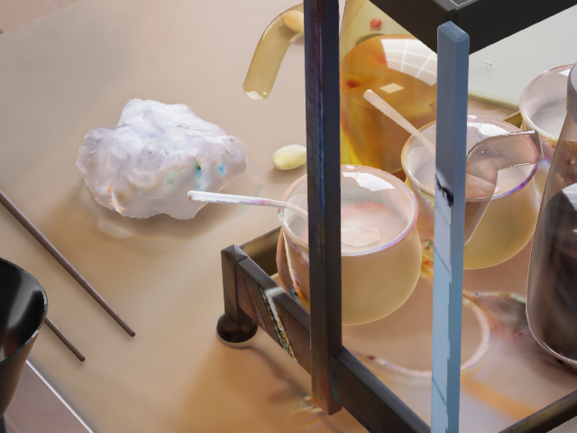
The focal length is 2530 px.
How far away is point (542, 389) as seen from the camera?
4.813 feet

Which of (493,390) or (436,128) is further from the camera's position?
(493,390)

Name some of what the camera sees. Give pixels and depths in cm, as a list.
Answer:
- dark brown chopsticks (124, 326): 155.1 cm
- spoon (389, 109): 153.8 cm
- crumpled plastic bag (149, 162): 160.5 cm

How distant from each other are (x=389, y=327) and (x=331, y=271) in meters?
0.118

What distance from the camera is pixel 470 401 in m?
1.461

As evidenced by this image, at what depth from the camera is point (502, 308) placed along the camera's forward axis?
1.519 m

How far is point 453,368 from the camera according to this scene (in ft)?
4.309

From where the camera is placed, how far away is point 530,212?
152.9cm

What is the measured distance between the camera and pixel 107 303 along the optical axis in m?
1.567

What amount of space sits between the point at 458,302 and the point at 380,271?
0.192 meters

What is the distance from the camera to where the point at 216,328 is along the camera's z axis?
1.547 metres

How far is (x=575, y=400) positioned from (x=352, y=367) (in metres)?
0.127

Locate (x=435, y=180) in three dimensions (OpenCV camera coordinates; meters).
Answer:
(0.072, -0.017, 1.241)

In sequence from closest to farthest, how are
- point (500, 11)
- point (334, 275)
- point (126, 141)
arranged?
point (500, 11) → point (334, 275) → point (126, 141)

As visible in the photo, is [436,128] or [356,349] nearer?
[436,128]

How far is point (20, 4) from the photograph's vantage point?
2954mm

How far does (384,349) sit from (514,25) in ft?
1.108

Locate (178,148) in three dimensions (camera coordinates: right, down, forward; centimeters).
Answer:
(-7.0, -4.3, 161.5)
